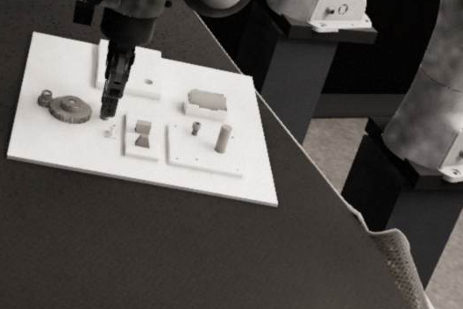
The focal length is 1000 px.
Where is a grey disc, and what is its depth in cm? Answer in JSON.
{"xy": [70, 112], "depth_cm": 146.9}
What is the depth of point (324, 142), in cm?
331.7
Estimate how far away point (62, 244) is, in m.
1.227
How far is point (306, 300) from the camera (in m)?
1.258
